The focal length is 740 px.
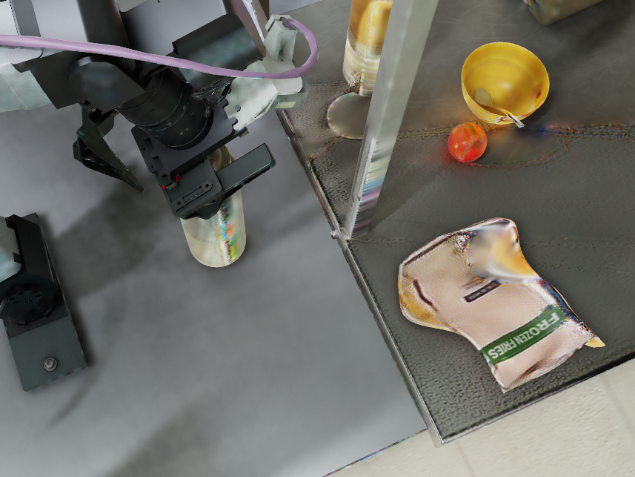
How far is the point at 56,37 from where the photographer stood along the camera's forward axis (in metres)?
0.47

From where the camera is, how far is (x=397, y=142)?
0.97m

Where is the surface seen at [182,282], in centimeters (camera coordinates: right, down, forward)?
(-16.6, 5.4, 90.5)

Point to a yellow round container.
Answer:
(519, 81)

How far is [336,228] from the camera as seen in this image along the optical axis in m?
0.94

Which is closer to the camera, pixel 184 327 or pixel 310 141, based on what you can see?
pixel 184 327

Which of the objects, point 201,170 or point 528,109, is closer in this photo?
point 201,170

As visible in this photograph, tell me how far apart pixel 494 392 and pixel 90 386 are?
0.47 meters

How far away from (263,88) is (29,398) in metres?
0.48

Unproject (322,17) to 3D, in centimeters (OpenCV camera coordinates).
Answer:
(0.7, -31.0, 104.2)

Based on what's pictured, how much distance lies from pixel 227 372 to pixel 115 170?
271mm

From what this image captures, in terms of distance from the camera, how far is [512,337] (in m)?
0.85

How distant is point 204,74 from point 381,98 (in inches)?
6.32

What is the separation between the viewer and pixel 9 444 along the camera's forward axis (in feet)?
2.70

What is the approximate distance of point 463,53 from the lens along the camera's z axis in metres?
1.03

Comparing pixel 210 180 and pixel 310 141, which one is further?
pixel 310 141

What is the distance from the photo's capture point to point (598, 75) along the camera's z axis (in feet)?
3.37

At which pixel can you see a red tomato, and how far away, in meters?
(467, 146), 0.931 meters

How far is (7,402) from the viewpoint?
2.761ft
